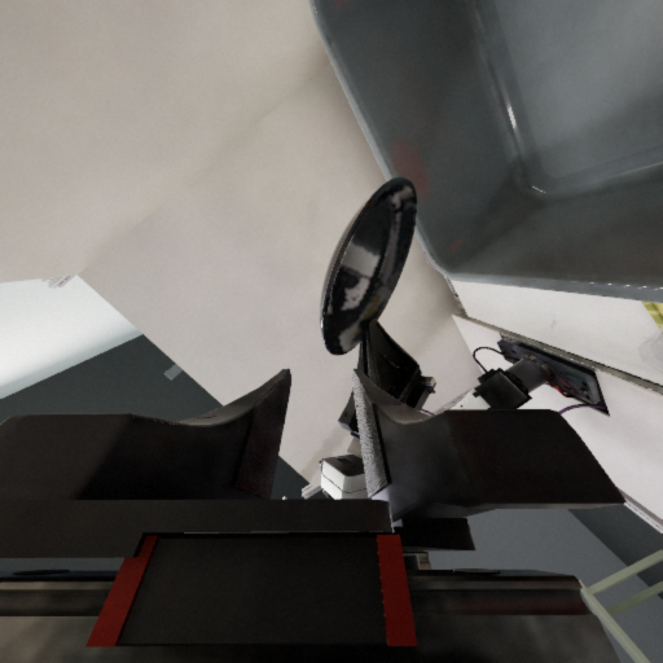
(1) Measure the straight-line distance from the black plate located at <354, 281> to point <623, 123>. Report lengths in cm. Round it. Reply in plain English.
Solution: The distance from the black plate located at <354, 281> to point <623, 123> is 29 centimetres.
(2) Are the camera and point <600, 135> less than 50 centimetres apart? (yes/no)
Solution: yes
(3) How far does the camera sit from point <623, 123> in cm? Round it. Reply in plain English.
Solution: Point <623, 123> is at a depth of 20 centimetres.
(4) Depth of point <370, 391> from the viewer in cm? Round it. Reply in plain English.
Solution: The distance between the camera and point <370, 391> comes out to 10 centimetres.
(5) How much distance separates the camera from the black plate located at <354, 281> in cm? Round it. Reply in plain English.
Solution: Measured from the camera, the black plate located at <354, 281> is 20 centimetres away.
